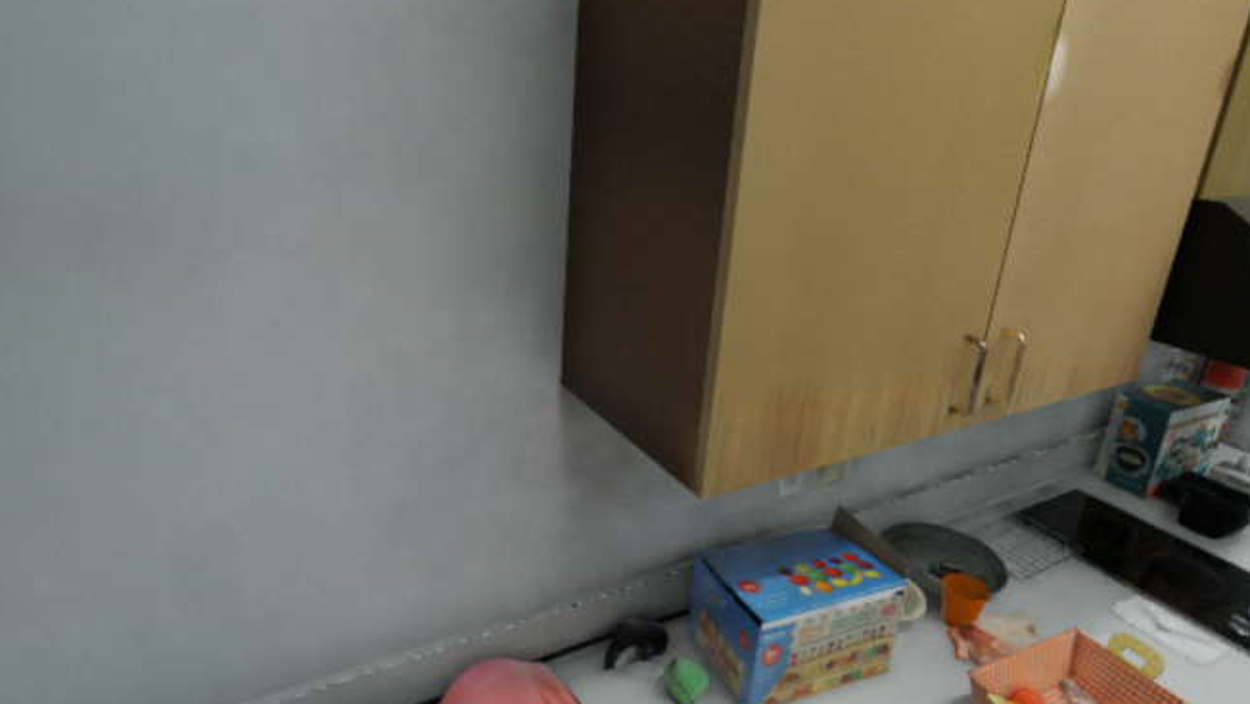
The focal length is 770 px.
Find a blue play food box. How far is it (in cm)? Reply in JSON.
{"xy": [765, 632], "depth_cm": 114.7}
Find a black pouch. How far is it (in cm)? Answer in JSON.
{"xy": [1203, 513], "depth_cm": 176.3}
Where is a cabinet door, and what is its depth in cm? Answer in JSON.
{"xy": [1101, 127], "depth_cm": 100.2}
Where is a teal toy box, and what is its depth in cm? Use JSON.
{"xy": [1147, 426], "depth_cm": 188.3}
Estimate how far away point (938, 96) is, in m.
0.83
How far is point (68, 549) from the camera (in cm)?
85.7
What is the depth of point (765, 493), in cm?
143.9
